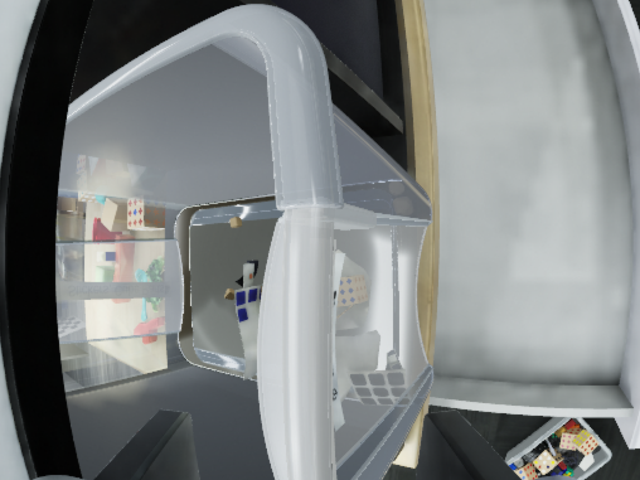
(1) Can you tell if point (607, 238) is more than 190 mm away from the camera? Yes or no?
Solution: Yes
(2) Can you tell if point (552, 360) is more than 800 mm away from the camera? Yes or no?
Solution: No
(3) Can you tell if point (13, 373) is more than 130 mm away from the camera? Yes or no?
Solution: No
(4) Can you tell if point (445, 93) is more than 300 mm away from the camera? Yes or no?
Solution: Yes
(5) Can you tell if point (566, 280) is more than 1100 mm away from the camera? Yes or no?
Solution: No
(6) Can you tell if point (622, 318) is more than 200 mm away from the camera? Yes or no?
Solution: Yes
